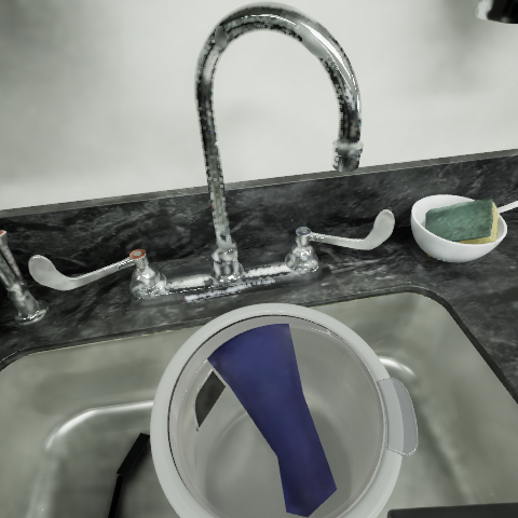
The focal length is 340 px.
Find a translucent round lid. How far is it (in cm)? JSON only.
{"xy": [230, 427], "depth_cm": 12.9}
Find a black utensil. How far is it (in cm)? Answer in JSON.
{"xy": [144, 437], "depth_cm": 44.4}
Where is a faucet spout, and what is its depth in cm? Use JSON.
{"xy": [312, 28], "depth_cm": 22.2}
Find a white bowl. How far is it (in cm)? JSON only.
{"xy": [450, 251], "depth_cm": 43.4}
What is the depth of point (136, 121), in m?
0.375
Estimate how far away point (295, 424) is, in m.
0.124
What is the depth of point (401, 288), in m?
0.444
